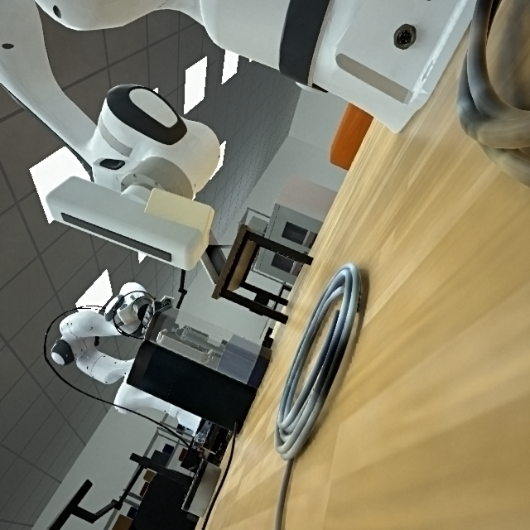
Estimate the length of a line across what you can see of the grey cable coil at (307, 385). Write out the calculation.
Physical size ≈ 14.0 cm
Opposite edges: (281, 457), (353, 263)
Apparent size = √((353 − 281)² + (457 − 263)²) = 207 px
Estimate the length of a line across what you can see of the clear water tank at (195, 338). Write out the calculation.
Physical size ≈ 26.2 cm
Opposite edges: (156, 321), (254, 365)
Apparent size = √((254 − 156)² + (365 − 321)²) = 107 px
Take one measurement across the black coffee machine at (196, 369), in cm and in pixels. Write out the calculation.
Physical size ≈ 30.6 cm
Opposite edges: (140, 345), (255, 394)
Apparent size = √((255 − 140)² + (394 − 345)²) = 125 px
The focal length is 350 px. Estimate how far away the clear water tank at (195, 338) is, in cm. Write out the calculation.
Depth = focal length × physical size ÷ apparent size = 350 × 26.2 ÷ 107 = 85.7 cm
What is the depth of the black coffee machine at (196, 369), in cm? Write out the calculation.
Depth = focal length × physical size ÷ apparent size = 350 × 30.6 ÷ 125 = 85.7 cm
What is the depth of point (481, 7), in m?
0.154
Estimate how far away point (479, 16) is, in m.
0.153
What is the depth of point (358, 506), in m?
0.119
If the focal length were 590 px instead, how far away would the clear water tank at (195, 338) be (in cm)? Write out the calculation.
Depth = focal length × physical size ÷ apparent size = 590 × 26.2 ÷ 107 = 144.5 cm
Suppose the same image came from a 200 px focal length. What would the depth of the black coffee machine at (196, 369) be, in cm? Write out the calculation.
Depth = focal length × physical size ÷ apparent size = 200 × 30.6 ÷ 125 = 49.0 cm
